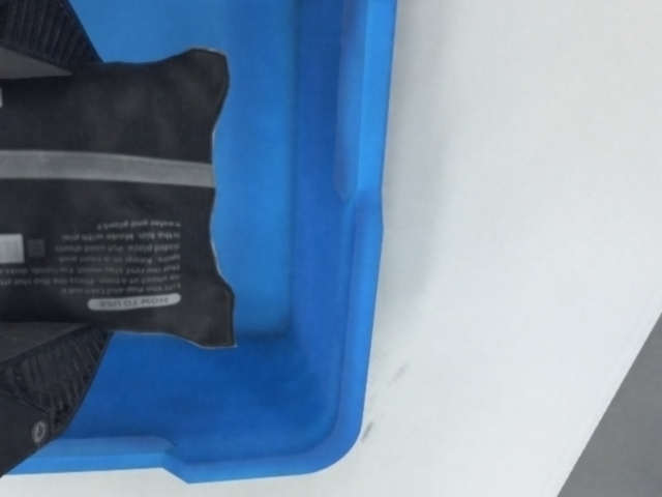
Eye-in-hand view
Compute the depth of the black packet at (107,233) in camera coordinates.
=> about 6.1 inches
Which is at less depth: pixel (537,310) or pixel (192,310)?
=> pixel (192,310)
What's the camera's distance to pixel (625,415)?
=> about 53.8 inches
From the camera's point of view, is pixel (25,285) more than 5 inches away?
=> yes
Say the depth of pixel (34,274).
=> about 6.2 inches
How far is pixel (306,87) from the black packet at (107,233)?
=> about 5.5 inches
